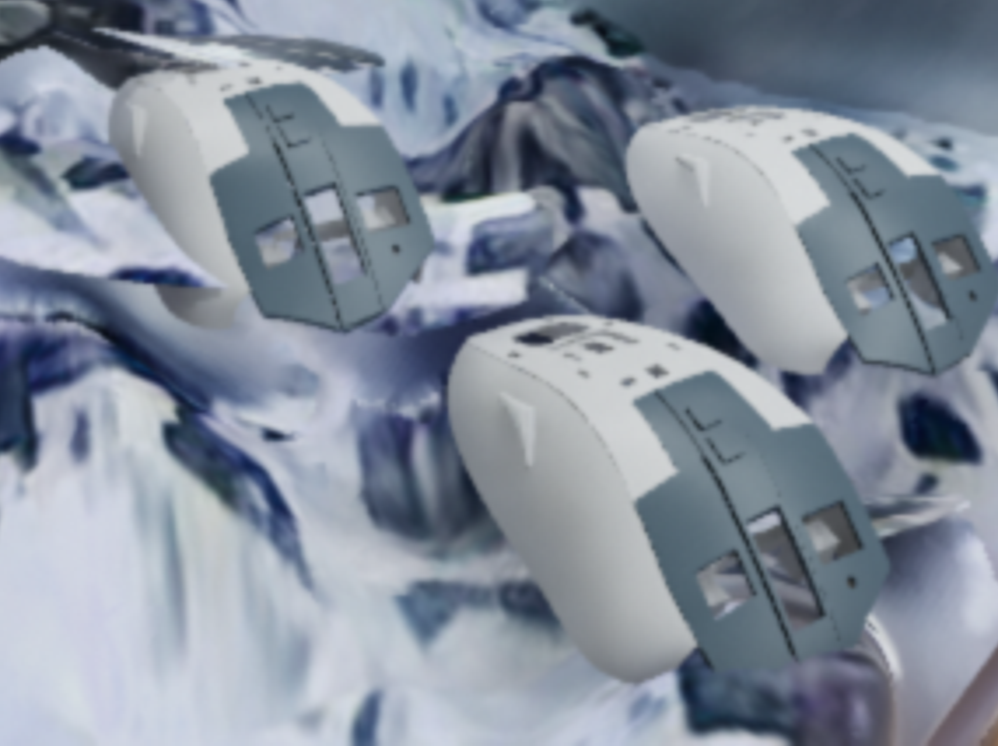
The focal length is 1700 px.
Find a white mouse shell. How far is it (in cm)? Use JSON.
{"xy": [828, 183], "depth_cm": 44.2}
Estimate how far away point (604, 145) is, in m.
0.555
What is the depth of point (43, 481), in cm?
37.7
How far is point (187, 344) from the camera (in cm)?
43.7
